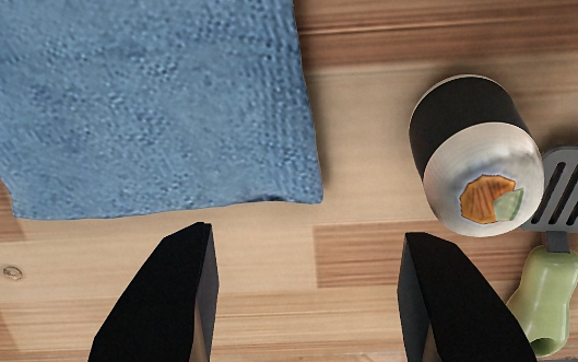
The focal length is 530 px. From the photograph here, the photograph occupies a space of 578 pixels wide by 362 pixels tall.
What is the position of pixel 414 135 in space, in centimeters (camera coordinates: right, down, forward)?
(3.7, -1.3, 15.4)

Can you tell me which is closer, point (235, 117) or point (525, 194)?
point (525, 194)

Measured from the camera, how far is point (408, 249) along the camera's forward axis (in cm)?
12.0

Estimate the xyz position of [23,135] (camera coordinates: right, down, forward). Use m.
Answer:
(-0.083, -0.014, 0.168)

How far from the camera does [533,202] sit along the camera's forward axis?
0.446 feet

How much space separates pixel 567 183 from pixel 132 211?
144 millimetres

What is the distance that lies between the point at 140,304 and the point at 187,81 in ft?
0.247

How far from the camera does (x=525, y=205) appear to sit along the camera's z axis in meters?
0.135

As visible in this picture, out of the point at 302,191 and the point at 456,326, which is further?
the point at 302,191

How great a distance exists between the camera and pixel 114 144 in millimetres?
168

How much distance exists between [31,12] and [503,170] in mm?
133

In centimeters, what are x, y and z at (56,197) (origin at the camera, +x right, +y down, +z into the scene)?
(-7.8, 0.5, 18.0)

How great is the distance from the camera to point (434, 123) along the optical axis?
0.145 meters

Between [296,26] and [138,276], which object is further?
[296,26]

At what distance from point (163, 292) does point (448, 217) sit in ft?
0.251

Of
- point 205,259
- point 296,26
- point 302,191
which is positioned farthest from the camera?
point 302,191

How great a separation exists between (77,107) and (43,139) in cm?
1.7

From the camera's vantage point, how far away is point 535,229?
0.182 meters

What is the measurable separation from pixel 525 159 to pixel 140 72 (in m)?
0.108

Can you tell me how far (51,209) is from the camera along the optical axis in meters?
0.183

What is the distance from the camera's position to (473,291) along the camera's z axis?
105mm

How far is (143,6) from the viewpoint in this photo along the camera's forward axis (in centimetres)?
14.4

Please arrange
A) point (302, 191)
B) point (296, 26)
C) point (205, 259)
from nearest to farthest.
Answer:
1. point (205, 259)
2. point (296, 26)
3. point (302, 191)
